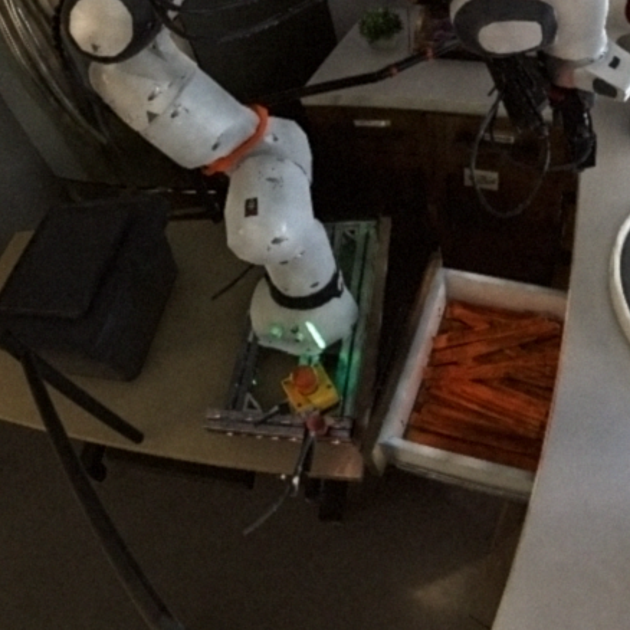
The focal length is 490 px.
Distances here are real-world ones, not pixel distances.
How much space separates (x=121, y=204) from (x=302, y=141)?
536mm

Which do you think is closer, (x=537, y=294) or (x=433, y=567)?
(x=537, y=294)

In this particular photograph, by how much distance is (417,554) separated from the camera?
4.318 feet

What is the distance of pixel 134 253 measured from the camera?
0.90 meters

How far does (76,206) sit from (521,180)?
113.8cm

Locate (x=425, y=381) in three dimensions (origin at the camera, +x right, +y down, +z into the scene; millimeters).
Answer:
(203, 125, 883)

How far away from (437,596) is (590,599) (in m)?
0.89

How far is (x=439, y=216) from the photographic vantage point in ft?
4.73

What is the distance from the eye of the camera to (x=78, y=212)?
103.8cm

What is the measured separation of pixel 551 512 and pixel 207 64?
116.6 centimetres

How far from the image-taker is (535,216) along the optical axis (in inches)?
50.10

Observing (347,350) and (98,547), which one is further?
(98,547)

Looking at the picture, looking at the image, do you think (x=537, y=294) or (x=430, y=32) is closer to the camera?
(x=537, y=294)

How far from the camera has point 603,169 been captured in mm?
842

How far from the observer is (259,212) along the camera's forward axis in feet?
1.88

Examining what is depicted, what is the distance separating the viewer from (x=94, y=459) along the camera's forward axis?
156.6 cm

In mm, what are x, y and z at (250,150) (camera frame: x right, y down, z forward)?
(-88, -220, 626)

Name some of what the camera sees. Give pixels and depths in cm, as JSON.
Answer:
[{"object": "black bin", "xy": [95, 301], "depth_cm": 85.6}]
